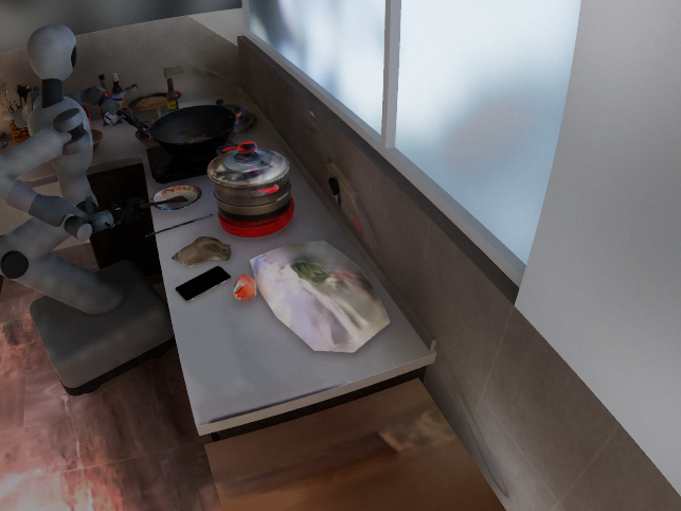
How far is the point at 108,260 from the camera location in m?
2.332

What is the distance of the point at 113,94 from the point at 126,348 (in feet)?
3.571

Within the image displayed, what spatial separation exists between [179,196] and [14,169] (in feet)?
2.052

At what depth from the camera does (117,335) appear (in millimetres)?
1905

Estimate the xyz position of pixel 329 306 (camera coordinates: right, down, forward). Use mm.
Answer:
(-26, 130, 1271)

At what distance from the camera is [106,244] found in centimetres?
227.7

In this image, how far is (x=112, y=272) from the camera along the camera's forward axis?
219.3cm

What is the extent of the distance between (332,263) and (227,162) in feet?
1.555

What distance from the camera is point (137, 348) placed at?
6.572 ft

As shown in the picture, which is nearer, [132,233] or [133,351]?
[133,351]

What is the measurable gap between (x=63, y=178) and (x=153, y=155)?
41.6 centimetres

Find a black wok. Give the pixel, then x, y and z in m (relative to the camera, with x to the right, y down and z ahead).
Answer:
(197, 123), at (-0.602, -0.555, 2.020)

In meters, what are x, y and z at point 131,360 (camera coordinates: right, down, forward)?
(-0.886, 0.464, 2.008)

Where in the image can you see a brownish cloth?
(203, 253)

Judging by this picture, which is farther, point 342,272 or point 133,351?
point 133,351

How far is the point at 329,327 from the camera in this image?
1239 millimetres

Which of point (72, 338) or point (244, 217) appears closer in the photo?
point (244, 217)

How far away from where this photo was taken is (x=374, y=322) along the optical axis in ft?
4.148

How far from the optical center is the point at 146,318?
1984mm
